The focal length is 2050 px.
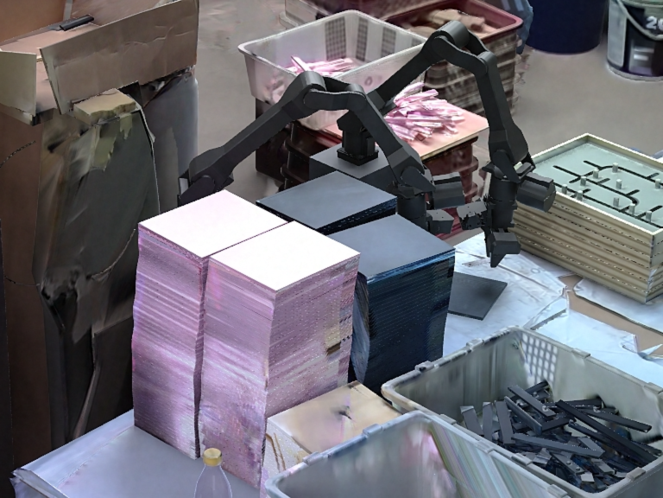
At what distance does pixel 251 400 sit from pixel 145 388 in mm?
260

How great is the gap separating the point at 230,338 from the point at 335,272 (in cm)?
21.0

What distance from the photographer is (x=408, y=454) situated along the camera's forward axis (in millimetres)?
3429

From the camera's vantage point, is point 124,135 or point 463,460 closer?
point 463,460

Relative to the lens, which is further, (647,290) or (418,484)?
(647,290)

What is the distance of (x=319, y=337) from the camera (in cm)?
348.9

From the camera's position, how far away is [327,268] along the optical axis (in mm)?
3427

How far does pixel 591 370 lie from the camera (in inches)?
142.06

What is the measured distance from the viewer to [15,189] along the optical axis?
14.152 feet

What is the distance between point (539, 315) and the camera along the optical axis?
4052 mm

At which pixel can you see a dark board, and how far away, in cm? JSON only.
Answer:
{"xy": [398, 240], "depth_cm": 368.8}

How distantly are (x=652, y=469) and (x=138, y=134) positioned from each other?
1.361 meters

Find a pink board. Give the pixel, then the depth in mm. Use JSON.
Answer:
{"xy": [276, 258], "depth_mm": 3441}

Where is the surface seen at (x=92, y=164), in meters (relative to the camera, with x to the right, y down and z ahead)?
(-0.474, -0.167, 4.063)

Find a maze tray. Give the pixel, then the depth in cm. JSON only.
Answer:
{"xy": [573, 157], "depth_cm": 439.4}

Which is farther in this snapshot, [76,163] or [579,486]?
[76,163]

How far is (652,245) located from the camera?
13.288 ft

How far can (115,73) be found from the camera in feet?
13.660

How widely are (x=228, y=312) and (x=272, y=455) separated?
251 millimetres

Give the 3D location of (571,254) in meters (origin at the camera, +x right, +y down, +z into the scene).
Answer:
(0.493, 0.012, 4.210)
